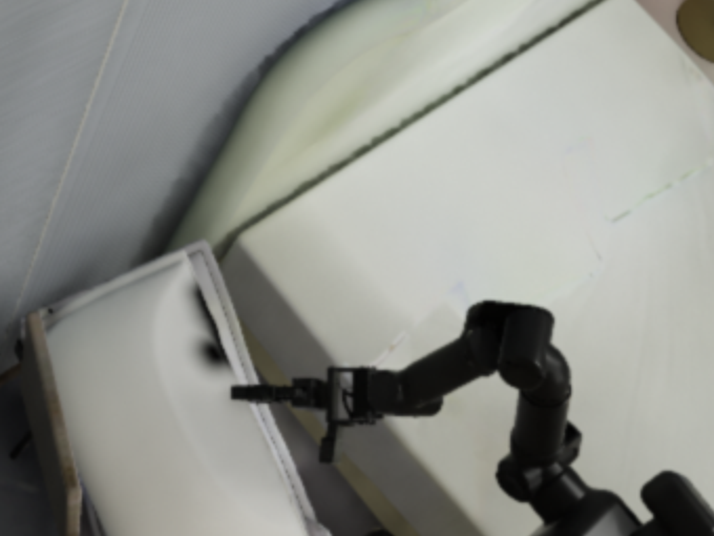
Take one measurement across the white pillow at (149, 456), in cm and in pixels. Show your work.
Real size ≈ 35.1 cm
Edges: (84, 485), (253, 411)
Size in pixels = sqrt((253 - 84)^2 + (485 - 411)^2) = 184 px
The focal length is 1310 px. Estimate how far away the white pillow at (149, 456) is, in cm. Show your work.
Depth = focal length * real size / size in pixels = 1310 * 35.1 / 184 = 249.9 cm
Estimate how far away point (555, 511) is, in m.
2.270
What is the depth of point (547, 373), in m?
2.087
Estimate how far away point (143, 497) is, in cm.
237.7
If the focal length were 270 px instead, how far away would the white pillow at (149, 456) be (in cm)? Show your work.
Depth = focal length * real size / size in pixels = 270 * 35.1 / 184 = 51.5 cm
